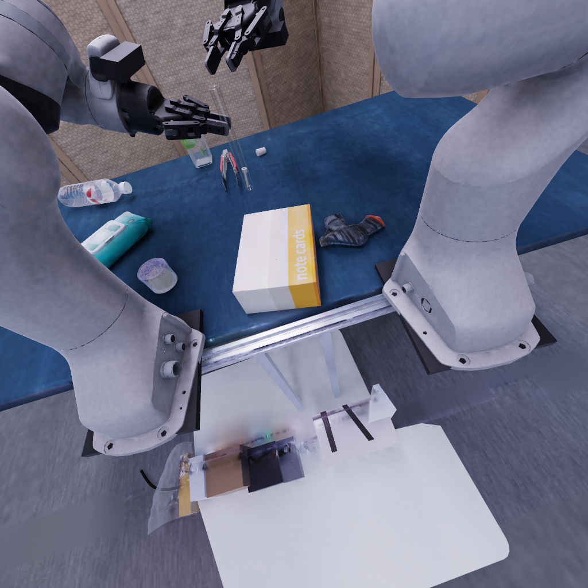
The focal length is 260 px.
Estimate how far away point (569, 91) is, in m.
0.198
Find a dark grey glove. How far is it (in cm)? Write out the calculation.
Pixel: (355, 235)
Edges: (326, 229), (380, 228)
Size in pixels = sqrt((380 - 326)^2 + (229 - 228)^2) = 54 px
Physical size: about 10.7 cm
Distance = focal length * physical size / size in pixels = 260 * 10.7 / 54 = 51.5 cm
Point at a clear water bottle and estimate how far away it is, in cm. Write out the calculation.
Pixel: (84, 193)
Edges: (87, 181), (91, 204)
Size in pixels = sqrt((91 - 87)^2 + (204 - 181)^2) = 23 px
Physical size: about 6.6 cm
Distance = focal length * physical size / size in pixels = 260 * 6.6 / 23 = 74.6 cm
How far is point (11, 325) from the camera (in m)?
0.257
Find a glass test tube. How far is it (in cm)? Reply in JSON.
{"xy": [225, 116], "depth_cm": 46.6}
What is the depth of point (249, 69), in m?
1.111
